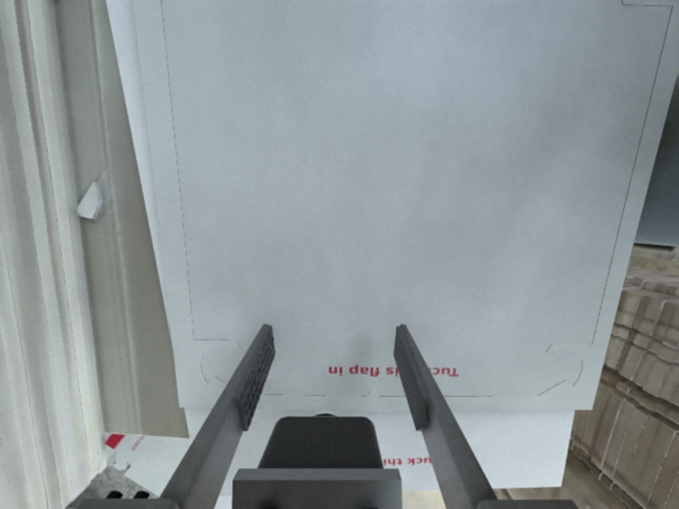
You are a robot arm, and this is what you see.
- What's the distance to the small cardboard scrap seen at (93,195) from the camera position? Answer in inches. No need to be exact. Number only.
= 8
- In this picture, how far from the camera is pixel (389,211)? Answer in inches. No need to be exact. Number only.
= 7
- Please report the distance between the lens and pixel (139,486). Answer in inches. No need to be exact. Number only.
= 46
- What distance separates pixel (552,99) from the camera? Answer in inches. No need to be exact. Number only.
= 6
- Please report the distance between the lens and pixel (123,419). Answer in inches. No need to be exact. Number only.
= 9
